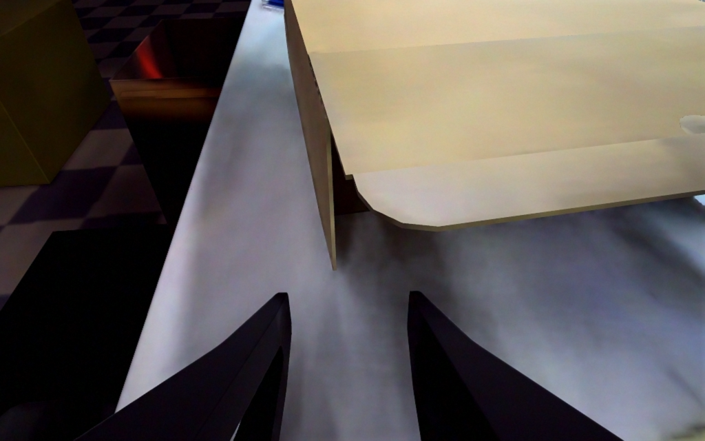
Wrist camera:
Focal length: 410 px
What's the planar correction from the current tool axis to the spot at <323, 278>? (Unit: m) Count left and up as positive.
[0.012, -0.034]
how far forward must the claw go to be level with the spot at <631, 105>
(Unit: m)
0.037
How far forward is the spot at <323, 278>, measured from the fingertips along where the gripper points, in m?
0.059
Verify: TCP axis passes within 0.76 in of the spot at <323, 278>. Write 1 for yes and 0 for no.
0
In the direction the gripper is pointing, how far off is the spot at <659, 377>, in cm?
1.2
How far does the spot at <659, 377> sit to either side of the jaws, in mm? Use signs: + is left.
-114
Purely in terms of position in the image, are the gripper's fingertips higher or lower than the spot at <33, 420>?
higher
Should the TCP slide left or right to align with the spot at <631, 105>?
right
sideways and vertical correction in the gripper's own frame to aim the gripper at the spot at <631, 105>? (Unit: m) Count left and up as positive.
[-0.087, 0.049]
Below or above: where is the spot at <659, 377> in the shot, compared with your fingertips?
below
